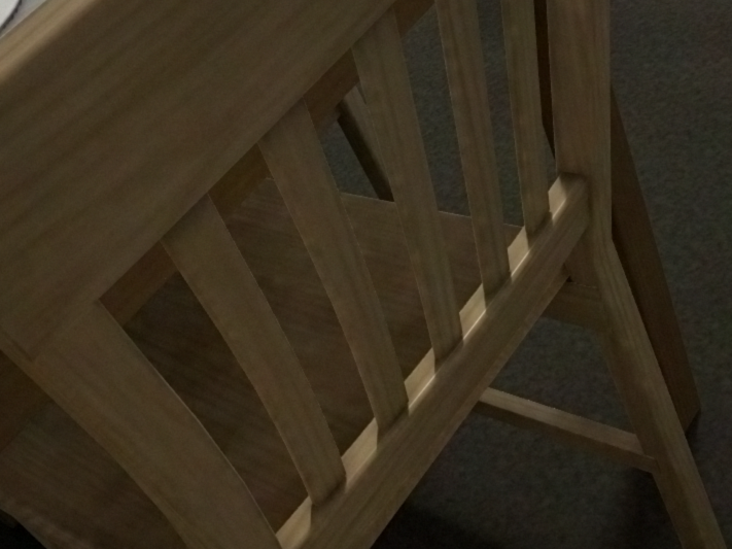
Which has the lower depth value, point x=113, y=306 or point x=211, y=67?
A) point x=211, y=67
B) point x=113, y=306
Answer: A)
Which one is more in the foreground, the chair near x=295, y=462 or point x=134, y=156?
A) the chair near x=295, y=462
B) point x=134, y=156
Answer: B)
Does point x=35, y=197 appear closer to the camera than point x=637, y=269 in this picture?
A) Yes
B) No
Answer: A)
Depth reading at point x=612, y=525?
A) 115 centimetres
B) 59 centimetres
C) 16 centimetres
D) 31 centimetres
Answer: A)
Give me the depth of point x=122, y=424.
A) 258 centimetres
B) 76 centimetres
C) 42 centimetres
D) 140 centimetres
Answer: C)
